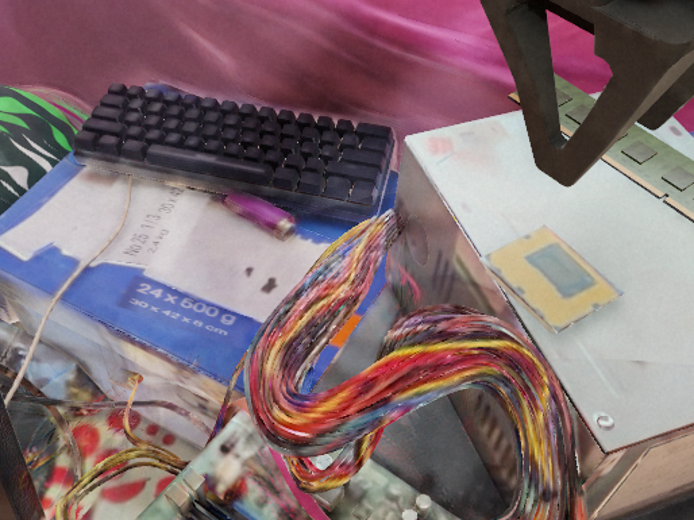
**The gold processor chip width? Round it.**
0.04 m

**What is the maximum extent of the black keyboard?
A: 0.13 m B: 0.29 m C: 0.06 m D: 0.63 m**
B

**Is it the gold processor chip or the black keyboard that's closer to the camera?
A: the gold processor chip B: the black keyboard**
A

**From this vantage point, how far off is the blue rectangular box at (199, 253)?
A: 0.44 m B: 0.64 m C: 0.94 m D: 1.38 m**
B

